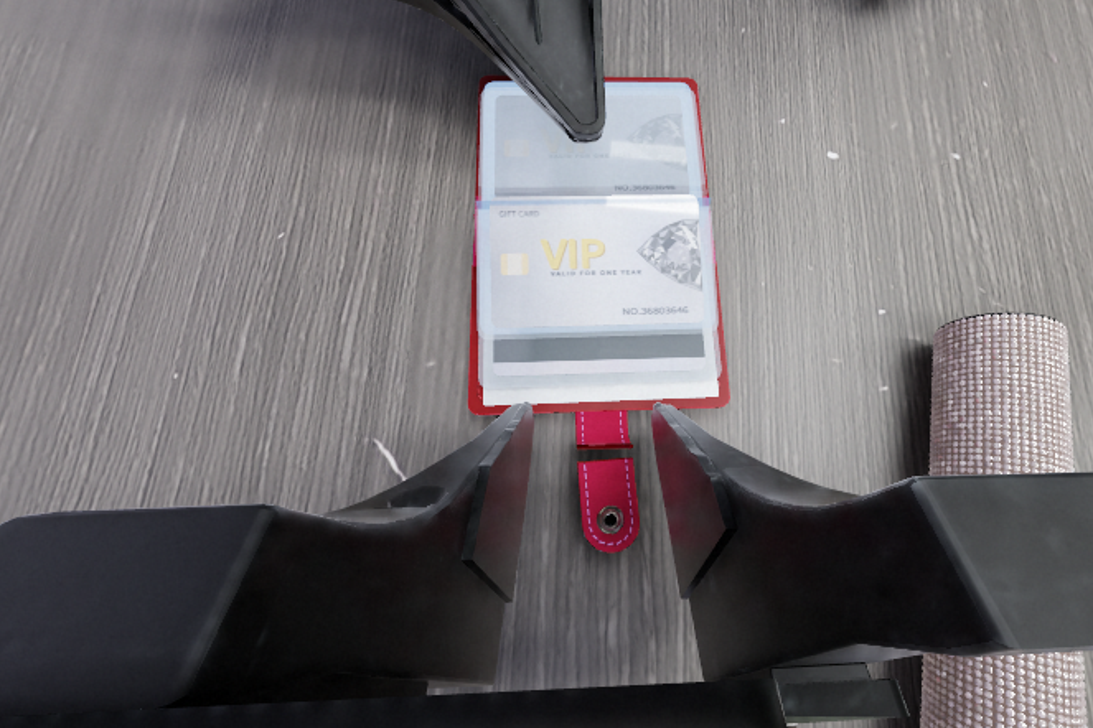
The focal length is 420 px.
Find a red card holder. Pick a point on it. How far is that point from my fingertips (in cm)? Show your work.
Where the fingertips would meet: at (590, 399), depth ≈ 14.2 cm
Red card holder: at (635, 294), depth ≈ 17.0 cm
Ahead = object depth − fingertip depth = 17.0 − 14.2 = 2.8 cm
Right of the fingertips ≈ 1.7 cm
Down from the fingertips ≈ -4.1 cm
Total distance = √(ahead² + right² + down²) = √(2.8² + 1.7² + (-4.1)²) = 5.2 cm
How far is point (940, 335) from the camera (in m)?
0.168
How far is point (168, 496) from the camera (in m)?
0.157
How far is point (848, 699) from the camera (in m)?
0.066
